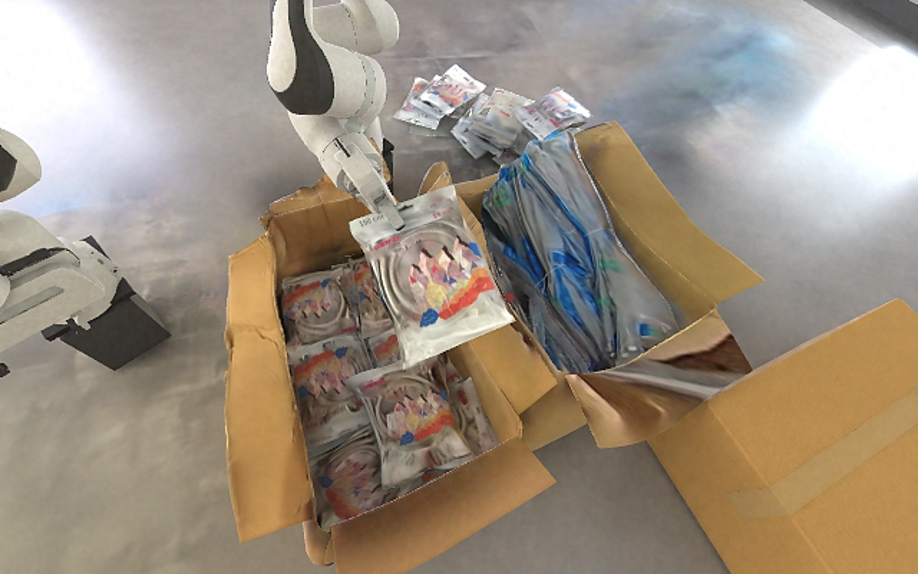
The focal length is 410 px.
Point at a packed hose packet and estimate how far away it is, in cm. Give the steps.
Pixel: (301, 312)
Endpoints: (284, 322), (348, 308)
Size in pixels = √((348 - 284)² + (322 - 308)²) = 66 px
True size ≈ 15.2 cm
Distance = focal length × true size / size in pixels = 410 × 15.2 / 66 = 94.4 cm
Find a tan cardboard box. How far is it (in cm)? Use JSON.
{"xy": [618, 399], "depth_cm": 77.2}
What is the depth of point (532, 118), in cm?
138.5
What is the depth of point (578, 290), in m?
1.030
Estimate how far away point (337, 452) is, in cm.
85.1
